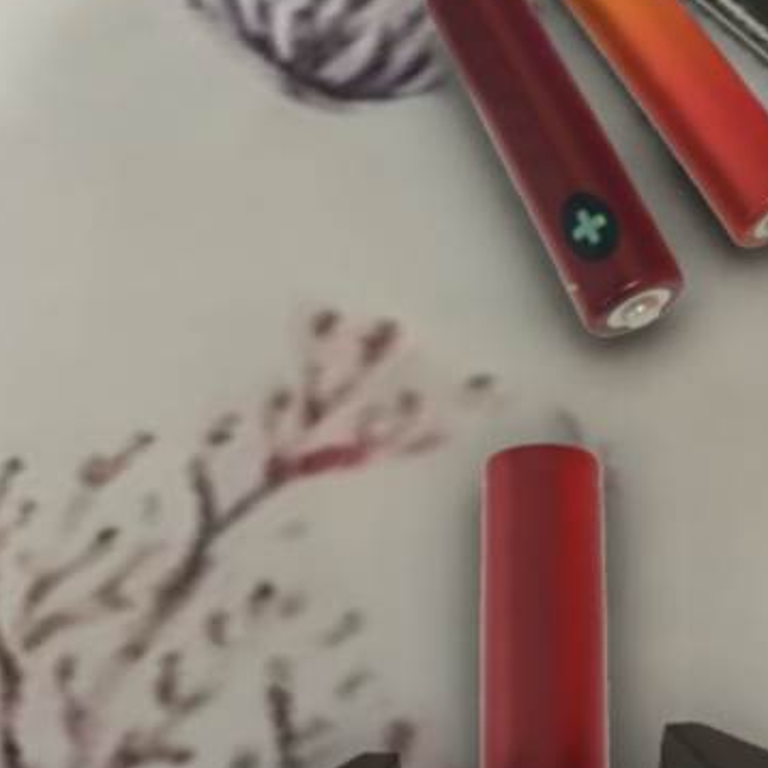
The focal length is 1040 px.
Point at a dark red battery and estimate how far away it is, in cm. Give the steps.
Position in the image: (490, 52)
Opposite edges: (506, 164), (598, 118)
Apparent size = √((598 − 506)² + (164 − 118)²) = 103 px
Real size ≈ 1.0 cm
Distance from the camera = focal length × real size ÷ apparent size = 1040 × 1.0 ÷ 103 = 10.1 cm
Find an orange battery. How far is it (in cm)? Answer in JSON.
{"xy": [734, 153], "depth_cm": 9.5}
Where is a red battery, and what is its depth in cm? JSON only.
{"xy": [528, 483], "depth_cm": 8.2}
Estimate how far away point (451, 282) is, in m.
0.102
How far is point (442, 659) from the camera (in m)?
0.087
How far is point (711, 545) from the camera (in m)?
0.091
